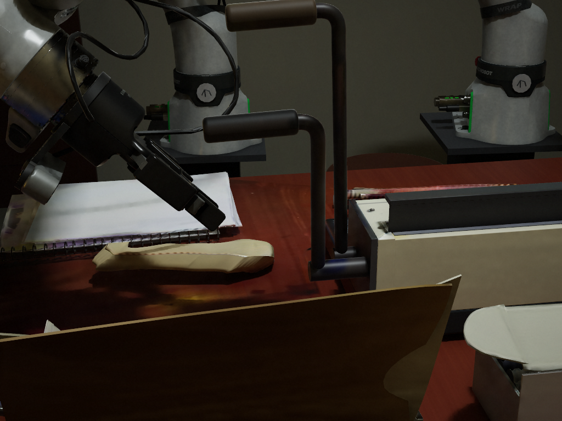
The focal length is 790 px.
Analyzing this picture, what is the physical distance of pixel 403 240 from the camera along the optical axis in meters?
0.77

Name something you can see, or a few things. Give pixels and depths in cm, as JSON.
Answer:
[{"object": "thin flat sheet", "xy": [33, 214], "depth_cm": 112.9}]

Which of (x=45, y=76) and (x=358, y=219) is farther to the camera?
(x=358, y=219)

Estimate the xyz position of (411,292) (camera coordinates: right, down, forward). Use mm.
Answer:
(79, 50, 484)

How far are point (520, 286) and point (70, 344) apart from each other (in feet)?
1.66

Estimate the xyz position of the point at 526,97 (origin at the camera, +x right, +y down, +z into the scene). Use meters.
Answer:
(0.434, -0.201, 1.404)

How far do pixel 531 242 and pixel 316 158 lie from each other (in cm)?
24.9

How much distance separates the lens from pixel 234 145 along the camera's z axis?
1.41 meters

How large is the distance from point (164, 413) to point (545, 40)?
3.632ft

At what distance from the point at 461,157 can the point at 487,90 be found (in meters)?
0.14

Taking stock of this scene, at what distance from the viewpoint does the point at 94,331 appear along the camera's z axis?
45.9cm

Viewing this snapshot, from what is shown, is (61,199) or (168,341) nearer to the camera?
(168,341)

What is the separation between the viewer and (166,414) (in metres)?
0.53

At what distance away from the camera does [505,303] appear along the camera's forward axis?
0.82 m

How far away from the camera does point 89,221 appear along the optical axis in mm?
1099

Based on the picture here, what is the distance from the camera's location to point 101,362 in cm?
48.0

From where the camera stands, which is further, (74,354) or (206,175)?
(206,175)

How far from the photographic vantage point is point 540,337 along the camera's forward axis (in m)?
0.66
